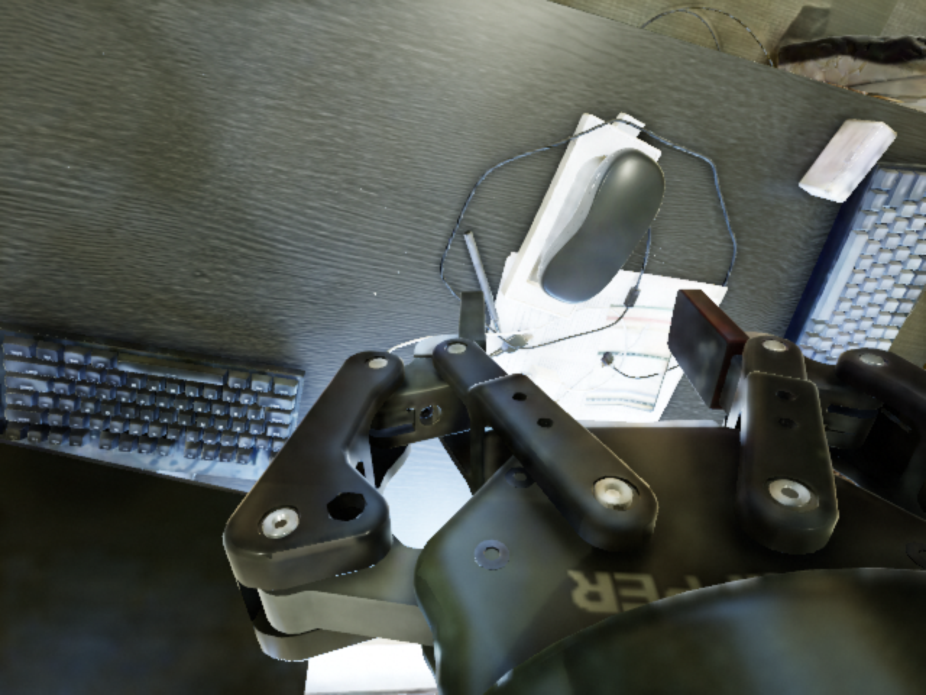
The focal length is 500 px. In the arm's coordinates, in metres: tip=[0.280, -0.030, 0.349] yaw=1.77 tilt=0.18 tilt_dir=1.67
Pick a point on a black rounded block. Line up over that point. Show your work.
Black rounded block: at (621, 210)
Where the gripper would land: (438, 146)
Gap right in the picture ≈ 0.174 m
Gap up in the picture ≈ -0.061 m
Picture right, in the arm's axes = (cos(yaw), sin(yaw)) = (cos(1.77), sin(1.77)) = (-0.198, 0.980)
Picture up, in the arm's axes = (-sin(yaw), cos(yaw)) = (-0.980, -0.198)
Move = gap right × picture right + gap up × picture up = 0.174 × (-0.198, 0.980) + (-0.061) × (-0.980, -0.198) = (0.025, 0.183) m
Goal = tip + move = (0.280, -0.030) + (0.025, 0.183) = (0.305, 0.153) m
Length of the move = √(0.025² + 0.183²) = 0.185 m
Lined up before the move (within 0.02 m)? 0.185 ≥ 0.02, so no
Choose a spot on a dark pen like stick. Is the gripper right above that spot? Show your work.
Dark pen like stick: at (481, 274)
Where the gripper would land: (438, 146)
Gap right in the picture ≈ 0.041 m
Gap up in the picture ≈ -0.136 m
Picture right, in the arm's axes = (cos(yaw), sin(yaw)) = (cos(1.77), sin(1.77)) = (-0.198, 0.980)
Picture up, in the arm's axes = (-sin(yaw), cos(yaw)) = (-0.980, -0.198)
Move = gap right × picture right + gap up × picture up = 0.041 × (-0.198, 0.980) + (-0.136) × (-0.980, -0.198) = (0.125, 0.067) m
Goal = tip + move = (0.280, -0.030) + (0.125, 0.067) = (0.405, 0.037) m
Length of the move = √(0.125² + 0.067²) = 0.142 m
Lined up (within 0.02 m)? 0.142 ≥ 0.02, so no
